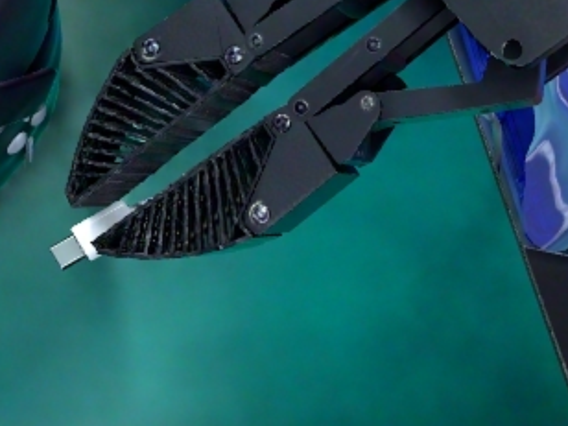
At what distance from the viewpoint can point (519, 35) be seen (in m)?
0.24

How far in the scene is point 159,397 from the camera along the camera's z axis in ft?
1.33

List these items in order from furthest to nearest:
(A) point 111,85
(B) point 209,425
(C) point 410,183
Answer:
(C) point 410,183
(B) point 209,425
(A) point 111,85

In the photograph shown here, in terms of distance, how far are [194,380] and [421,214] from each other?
4.76 inches

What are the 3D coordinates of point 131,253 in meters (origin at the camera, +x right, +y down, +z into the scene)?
(-0.043, 0.011, 0.290)

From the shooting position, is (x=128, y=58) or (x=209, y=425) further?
(x=209, y=425)

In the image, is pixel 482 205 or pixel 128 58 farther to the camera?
pixel 482 205

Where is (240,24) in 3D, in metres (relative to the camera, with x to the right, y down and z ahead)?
(-0.012, -0.052, 0.283)

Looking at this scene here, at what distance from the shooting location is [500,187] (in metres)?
0.46

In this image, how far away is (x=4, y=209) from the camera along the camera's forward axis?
419 millimetres

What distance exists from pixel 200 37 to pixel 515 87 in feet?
0.29

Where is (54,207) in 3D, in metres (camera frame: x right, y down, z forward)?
(-0.093, -0.002, 0.422)

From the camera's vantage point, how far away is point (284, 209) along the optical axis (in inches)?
10.85

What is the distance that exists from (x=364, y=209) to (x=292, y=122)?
6.79 inches

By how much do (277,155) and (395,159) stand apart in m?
0.18

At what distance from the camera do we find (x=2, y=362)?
402 millimetres

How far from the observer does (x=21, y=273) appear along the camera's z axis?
0.41 m

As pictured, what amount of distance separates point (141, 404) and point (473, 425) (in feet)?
0.44

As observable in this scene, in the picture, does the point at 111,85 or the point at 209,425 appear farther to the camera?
the point at 209,425

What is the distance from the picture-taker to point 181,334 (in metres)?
0.41

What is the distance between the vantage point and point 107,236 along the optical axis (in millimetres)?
293

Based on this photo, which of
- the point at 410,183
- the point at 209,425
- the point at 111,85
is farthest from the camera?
the point at 410,183

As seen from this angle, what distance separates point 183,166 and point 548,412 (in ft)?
0.61
